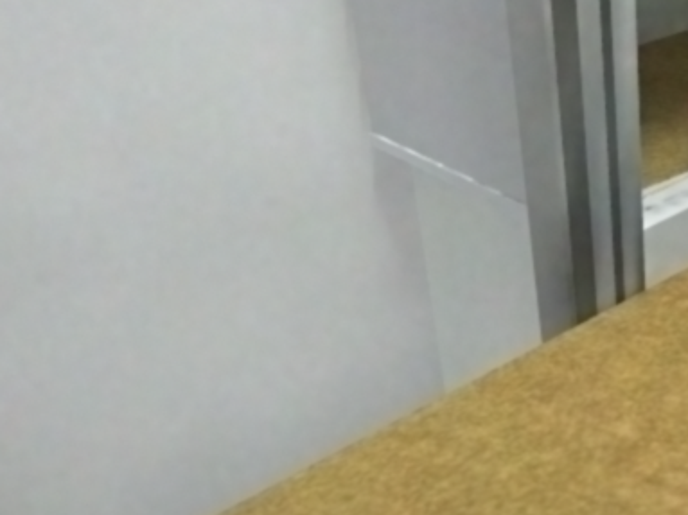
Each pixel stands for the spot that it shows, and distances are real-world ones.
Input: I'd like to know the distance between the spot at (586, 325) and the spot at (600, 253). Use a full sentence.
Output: A string stretched from the spot at (586, 325) to the spot at (600, 253) would measure 2.5 inches.
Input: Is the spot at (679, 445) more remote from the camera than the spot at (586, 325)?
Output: No.
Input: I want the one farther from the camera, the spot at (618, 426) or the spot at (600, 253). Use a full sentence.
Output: In terms of distance to the camera, between the spot at (618, 426) and the spot at (600, 253) the larger belongs to the spot at (600, 253).
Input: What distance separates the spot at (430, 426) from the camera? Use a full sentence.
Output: The distance from the camera to the spot at (430, 426) comes out to 20.1 inches.
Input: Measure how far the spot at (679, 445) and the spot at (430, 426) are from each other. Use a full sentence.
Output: The distance from the spot at (679, 445) to the spot at (430, 426) is 5.8 inches.
